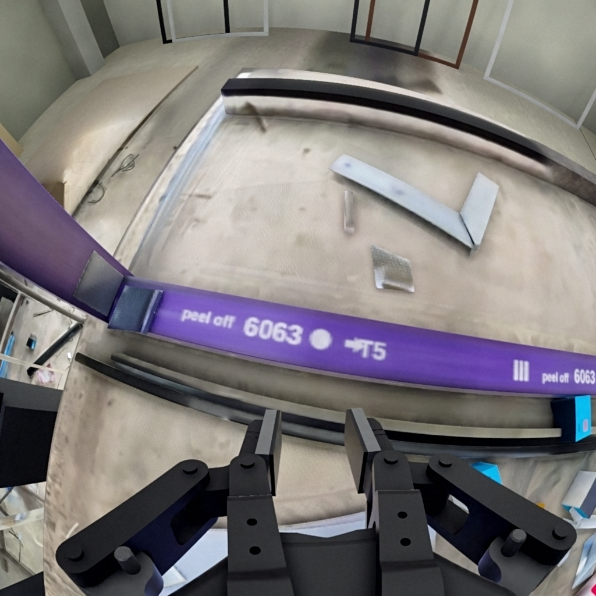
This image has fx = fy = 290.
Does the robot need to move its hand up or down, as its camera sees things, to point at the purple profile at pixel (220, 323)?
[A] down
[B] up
[B]
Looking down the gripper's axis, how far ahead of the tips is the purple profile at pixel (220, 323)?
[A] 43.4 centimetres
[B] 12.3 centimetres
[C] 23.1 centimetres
[B]
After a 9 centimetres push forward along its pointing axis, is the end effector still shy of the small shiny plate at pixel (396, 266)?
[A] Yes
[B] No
[A]
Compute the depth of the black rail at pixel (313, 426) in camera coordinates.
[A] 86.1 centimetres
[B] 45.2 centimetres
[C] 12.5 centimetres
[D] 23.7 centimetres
[D]
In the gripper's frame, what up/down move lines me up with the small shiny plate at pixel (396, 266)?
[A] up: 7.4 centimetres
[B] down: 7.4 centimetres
[A]
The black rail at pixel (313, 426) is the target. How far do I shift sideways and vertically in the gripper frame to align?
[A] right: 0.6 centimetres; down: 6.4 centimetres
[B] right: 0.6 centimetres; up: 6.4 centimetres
[A]
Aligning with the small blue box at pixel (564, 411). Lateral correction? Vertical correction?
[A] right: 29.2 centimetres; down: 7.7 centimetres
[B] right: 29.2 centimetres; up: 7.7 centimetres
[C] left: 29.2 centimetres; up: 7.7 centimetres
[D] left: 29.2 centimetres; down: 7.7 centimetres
[A]
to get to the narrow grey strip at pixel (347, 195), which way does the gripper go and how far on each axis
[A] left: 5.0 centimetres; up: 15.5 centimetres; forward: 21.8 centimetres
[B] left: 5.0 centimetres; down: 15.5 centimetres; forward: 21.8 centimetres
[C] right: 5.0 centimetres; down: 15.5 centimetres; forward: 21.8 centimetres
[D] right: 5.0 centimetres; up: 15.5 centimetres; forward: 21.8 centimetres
[D]
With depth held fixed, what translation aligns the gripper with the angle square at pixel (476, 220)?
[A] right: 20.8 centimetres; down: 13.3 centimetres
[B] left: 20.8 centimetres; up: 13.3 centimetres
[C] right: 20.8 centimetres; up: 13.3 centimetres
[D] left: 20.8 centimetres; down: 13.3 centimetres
[C]
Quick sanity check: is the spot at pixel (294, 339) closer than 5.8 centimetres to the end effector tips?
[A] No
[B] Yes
[A]
